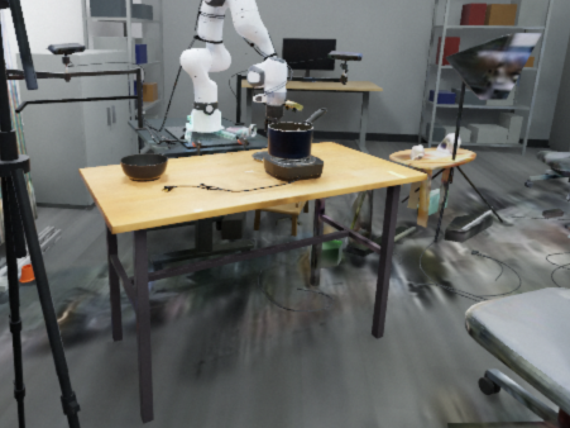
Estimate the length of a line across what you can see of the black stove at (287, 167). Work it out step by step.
Physical size ~ 21.4 cm
Edge pixels: (264, 167), (323, 169)
Size in the image = sqrt((323 - 264)**2 + (169 - 167)**2) = 59 px
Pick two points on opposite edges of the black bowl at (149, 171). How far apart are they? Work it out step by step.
Physical size ~ 15.6 cm
Edge pixels: (121, 167), (166, 167)
Size in the image = 166 - 121 = 45 px
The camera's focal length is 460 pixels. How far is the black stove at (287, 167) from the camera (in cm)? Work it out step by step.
Depth = focal length * physical size / size in the image = 460 * 21.4 / 59 = 166.8 cm
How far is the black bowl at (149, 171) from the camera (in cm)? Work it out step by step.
Depth = focal length * physical size / size in the image = 460 * 15.6 / 45 = 159.5 cm
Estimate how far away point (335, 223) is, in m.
2.136
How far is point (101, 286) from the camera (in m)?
2.316
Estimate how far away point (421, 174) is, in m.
1.756
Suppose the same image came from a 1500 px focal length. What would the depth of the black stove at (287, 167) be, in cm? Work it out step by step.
Depth = focal length * physical size / size in the image = 1500 * 21.4 / 59 = 544.1 cm
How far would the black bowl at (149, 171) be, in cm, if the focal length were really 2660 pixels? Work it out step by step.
Depth = focal length * physical size / size in the image = 2660 * 15.6 / 45 = 922.1 cm
